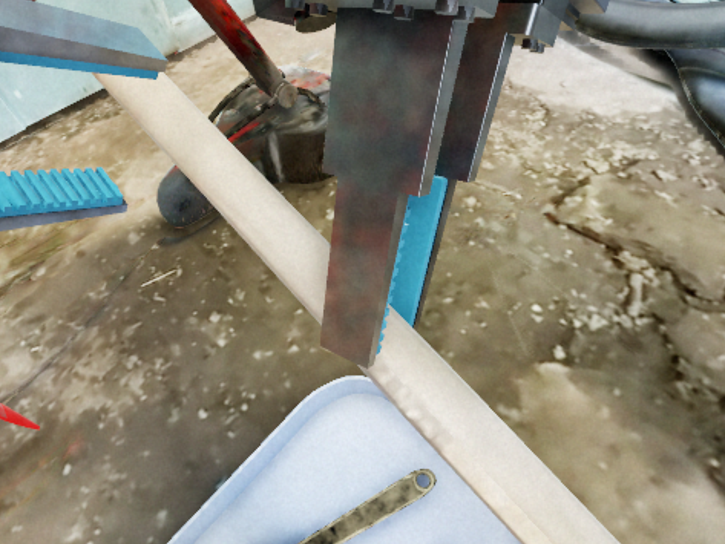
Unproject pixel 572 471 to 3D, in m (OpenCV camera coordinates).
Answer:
(0.146, 0.144, 0.337)

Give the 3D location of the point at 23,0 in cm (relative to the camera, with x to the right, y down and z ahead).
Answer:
(-8.4, -6.6, 11.1)

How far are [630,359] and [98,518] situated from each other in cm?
43.2

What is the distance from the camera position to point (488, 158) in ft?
1.71

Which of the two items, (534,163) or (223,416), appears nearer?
(223,416)

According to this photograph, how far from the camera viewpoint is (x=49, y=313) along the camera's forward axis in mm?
422

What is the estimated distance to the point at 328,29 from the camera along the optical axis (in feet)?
2.25

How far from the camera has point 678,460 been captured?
1.120 ft

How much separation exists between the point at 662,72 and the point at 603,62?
63 mm

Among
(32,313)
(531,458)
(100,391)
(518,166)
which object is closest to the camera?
(531,458)

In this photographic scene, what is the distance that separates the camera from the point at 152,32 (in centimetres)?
61.9

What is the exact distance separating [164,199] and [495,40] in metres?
0.39

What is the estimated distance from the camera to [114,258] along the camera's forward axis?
460 mm

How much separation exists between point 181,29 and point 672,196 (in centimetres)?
62.5

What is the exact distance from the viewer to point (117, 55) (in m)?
0.12

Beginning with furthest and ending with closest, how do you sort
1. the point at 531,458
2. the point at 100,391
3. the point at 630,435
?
the point at 100,391 → the point at 630,435 → the point at 531,458

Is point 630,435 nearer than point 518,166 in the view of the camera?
Yes

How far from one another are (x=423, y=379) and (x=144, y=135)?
569mm

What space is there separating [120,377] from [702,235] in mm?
535

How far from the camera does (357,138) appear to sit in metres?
0.11

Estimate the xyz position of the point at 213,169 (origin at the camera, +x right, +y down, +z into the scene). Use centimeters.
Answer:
(-5.0, -3.3, 15.0)

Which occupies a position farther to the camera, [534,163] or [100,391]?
[534,163]

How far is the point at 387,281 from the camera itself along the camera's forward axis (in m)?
0.12
